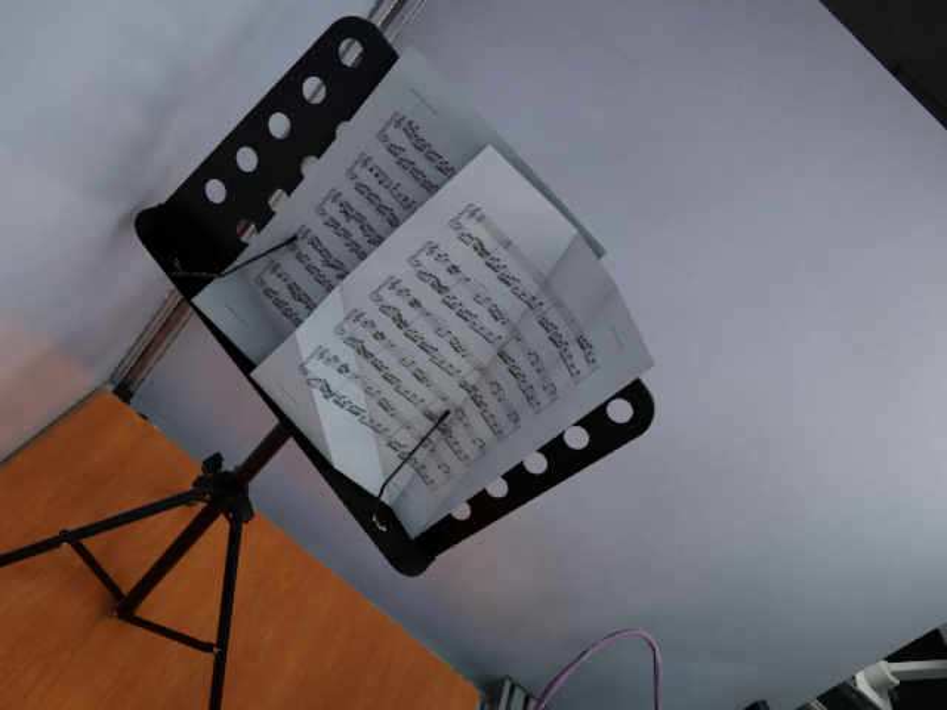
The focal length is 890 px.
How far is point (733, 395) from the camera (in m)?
1.105
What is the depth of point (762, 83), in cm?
94.5
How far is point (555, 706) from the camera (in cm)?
139.0
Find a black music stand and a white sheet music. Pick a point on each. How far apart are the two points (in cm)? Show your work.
Black music stand: at (201, 237), depth ≈ 77.7 cm
White sheet music: at (401, 335), depth ≈ 71.6 cm
Difference in the image plane ≈ 20.0 cm
Depth difference = 77.7 − 71.6 = 6.1 cm
Straight-line distance = √(difference in the image plane² + depth difference²) = √(20.0² + 6.1²) = 20.9 cm
